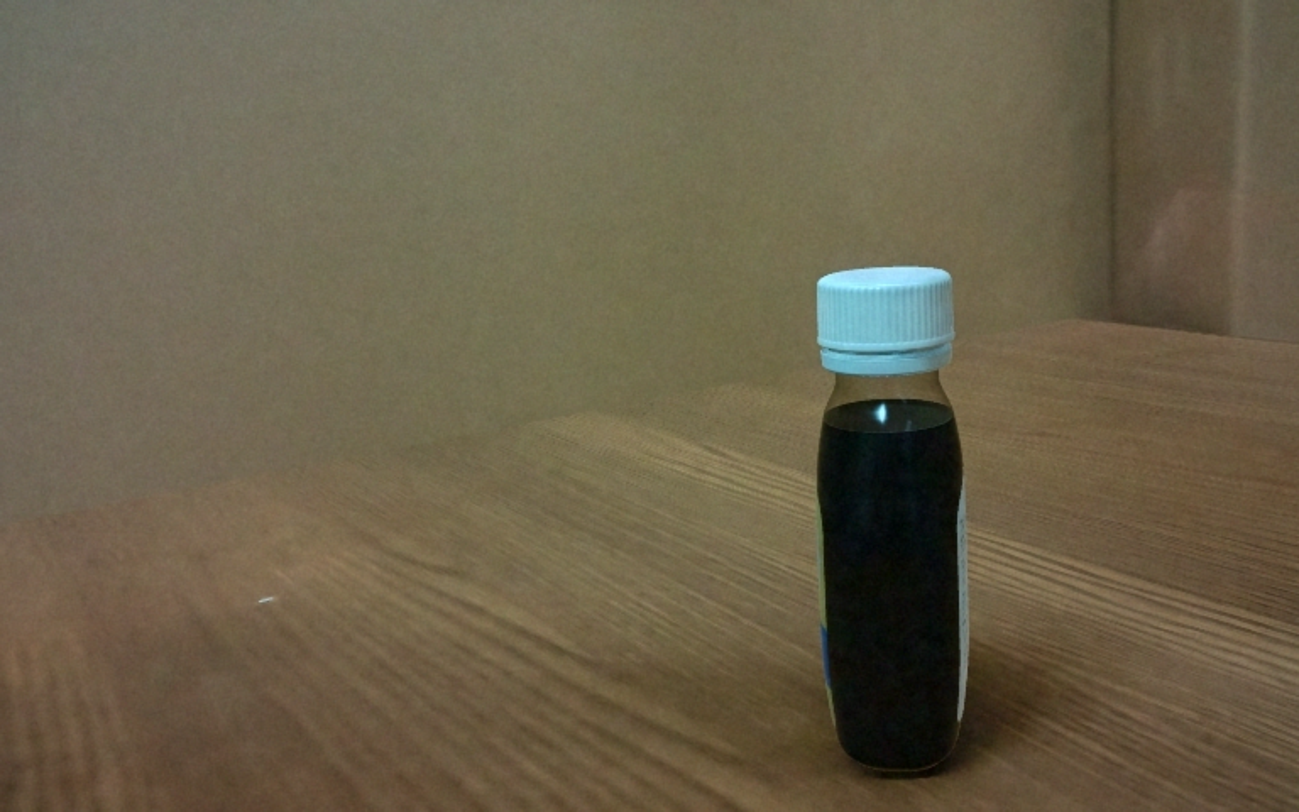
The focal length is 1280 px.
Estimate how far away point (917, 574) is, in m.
0.27
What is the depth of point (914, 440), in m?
0.28
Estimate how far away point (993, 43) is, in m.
0.81
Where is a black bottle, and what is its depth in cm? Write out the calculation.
Pixel: (882, 486)
Endpoints: (886, 352), (898, 771)
Size in the image = sqrt((898 - 886)**2 + (771 - 352)**2) = 419 px
Real size ~ 9.3 cm
Depth = focal length * real size / size in the image = 1280 * 9.3 / 419 = 28.4 cm
